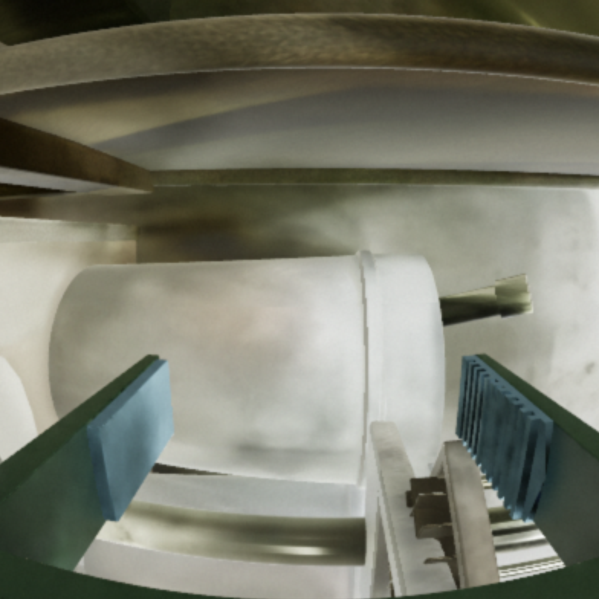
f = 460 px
> Pick the nearer of the spot at pixel x=330, y=330 and the spot at pixel x=527, y=430.
spot at pixel x=527, y=430
> Tell me the distance between the spot at pixel x=527, y=430 and the spot at pixel x=531, y=505. Give it in meters. Digits only.
0.017
> What's the range from the camera to the spot at pixel x=170, y=485? Give it in meters. Digits only.
0.345
> What's the depth of the spot at pixel x=83, y=326 in this frame? Give it in meters. Digits only.
0.274
> Is the spot at pixel x=531, y=505 out past 0.12 m from the camera?
no
> If I'm looking through this camera, how far away is the spot at pixel x=118, y=527? Give it in meters. Digits only.
0.202
> Distance of the spot at pixel x=527, y=546 from the lens? Give it in meters. Digits only.
0.192
